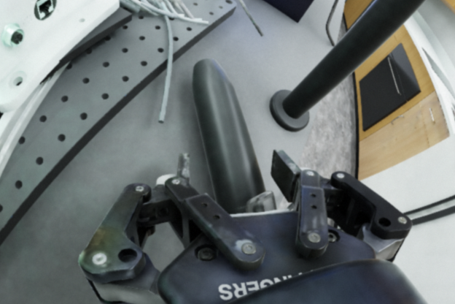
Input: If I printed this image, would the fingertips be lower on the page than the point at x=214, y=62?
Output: yes
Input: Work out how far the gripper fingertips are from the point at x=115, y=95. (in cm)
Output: 10.9 cm
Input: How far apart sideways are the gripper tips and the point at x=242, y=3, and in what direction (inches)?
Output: right 1.2 in
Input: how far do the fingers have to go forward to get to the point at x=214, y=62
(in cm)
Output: 6.3 cm
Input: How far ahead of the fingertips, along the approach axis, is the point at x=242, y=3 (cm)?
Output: 10.7 cm
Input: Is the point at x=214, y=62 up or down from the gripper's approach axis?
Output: up
